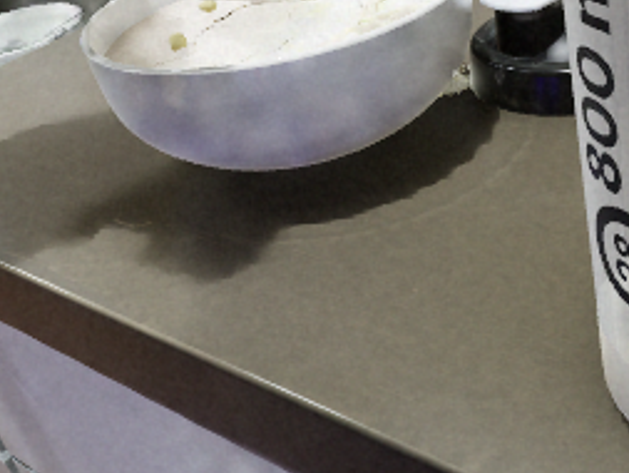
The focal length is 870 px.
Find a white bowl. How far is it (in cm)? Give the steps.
Position in the image: (267, 110)
Endpoints: (110, 106), (471, 4)
Size in pixels = √((471 - 110)² + (106 - 4)²) = 375 px
Real size ≈ 14.5 cm
Depth = focal length · real size / size in pixels = 870 · 14.5 / 375 = 33.6 cm
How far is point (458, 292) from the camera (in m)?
0.287
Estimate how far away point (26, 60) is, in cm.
55.9
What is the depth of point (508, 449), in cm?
22.8
